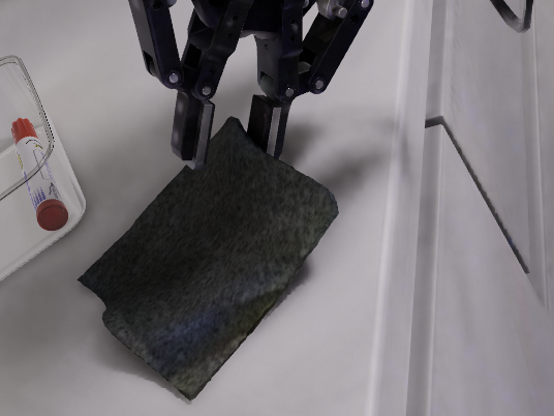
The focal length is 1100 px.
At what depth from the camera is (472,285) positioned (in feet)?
2.113

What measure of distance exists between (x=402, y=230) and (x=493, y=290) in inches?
5.86

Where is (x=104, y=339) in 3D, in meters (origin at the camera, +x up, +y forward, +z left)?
(-0.070, 0.586, 0.092)

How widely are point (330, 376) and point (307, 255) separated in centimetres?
6.5

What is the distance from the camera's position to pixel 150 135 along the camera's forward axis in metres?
0.710

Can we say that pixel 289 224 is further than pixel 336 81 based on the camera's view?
No

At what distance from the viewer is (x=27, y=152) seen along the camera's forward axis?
730 millimetres

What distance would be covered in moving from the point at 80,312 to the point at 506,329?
0.858 feet

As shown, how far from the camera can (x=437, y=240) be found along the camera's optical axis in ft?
1.994

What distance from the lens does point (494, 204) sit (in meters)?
0.731

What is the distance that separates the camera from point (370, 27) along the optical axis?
66.9 cm

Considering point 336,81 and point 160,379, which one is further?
point 336,81

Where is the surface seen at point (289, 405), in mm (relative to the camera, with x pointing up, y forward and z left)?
(-87, 489, -6)

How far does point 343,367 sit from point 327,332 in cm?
2.5

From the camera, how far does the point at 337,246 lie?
54.6 cm

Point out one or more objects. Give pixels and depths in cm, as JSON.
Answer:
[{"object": "dark cloth", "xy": [244, 245], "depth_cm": 55.7}]

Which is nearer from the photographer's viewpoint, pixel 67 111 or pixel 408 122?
pixel 408 122

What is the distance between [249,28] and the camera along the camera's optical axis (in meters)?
0.546
